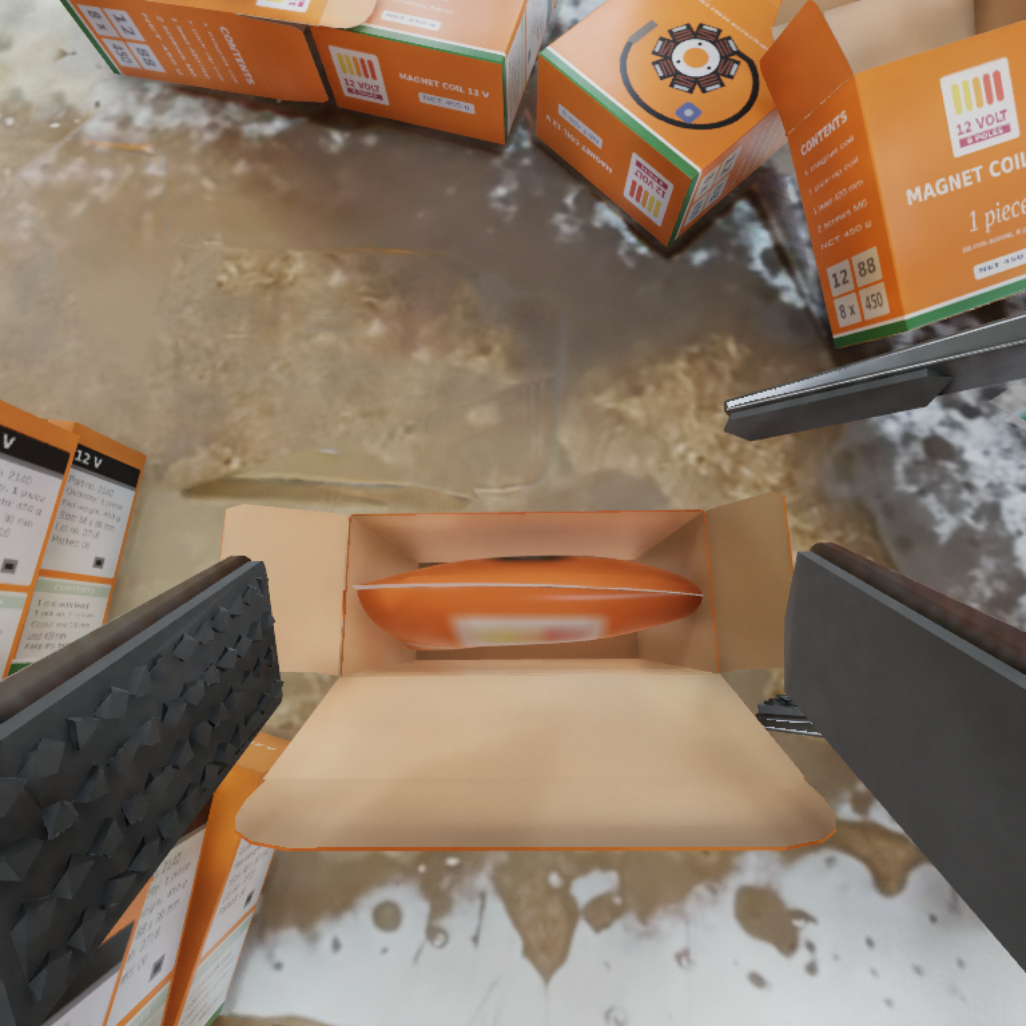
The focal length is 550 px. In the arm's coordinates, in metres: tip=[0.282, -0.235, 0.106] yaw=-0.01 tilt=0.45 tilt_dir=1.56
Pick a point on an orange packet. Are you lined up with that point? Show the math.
Orange packet: pixel (557, 592)
Where the gripper would land: (527, 631)
Offset right in the picture ≈ 0.009 m
Offset up in the picture ≈ 0.011 m
Picture right, in the arm's axes = (cos(yaw), sin(yaw)) = (cos(-0.01), sin(-0.01)) = (1.000, -0.010)
Picture up, in the arm's axes = (-sin(yaw), cos(yaw)) = (0.010, 1.000)
Move = offset right · picture right + offset up · picture up = 0.009 · (1.000, -0.010) + 0.011 · (0.010, 1.000) = (0.009, 0.011) m
Goal = tip + move = (0.282, -0.235) + (0.009, 0.011) = (0.291, -0.224) m
Distance to move = √(0.009² + 0.011²) = 0.014 m
Lined up (within 0.02 m)? 0.014 < 0.02, so yes
